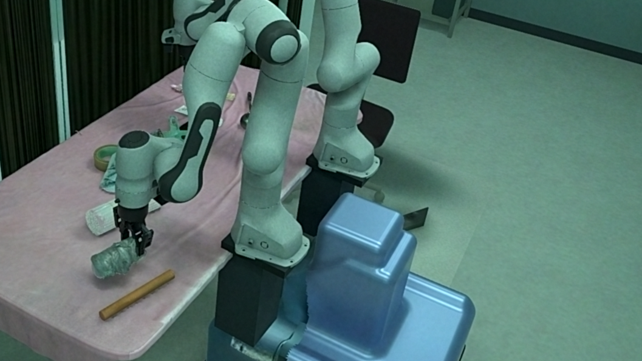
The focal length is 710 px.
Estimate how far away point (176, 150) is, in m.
1.672
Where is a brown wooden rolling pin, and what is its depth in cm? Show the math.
Pixel: (124, 300)
Endpoints: (100, 317), (173, 273)
Apparent size = √((173 - 100)² + (317 - 273)²) = 85 px
Physical size ≈ 21.9 cm
Depth = focal length × physical size / apparent size = 710 × 21.9 / 85 = 182.9 cm
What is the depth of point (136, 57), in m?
3.051
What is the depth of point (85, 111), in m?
3.057
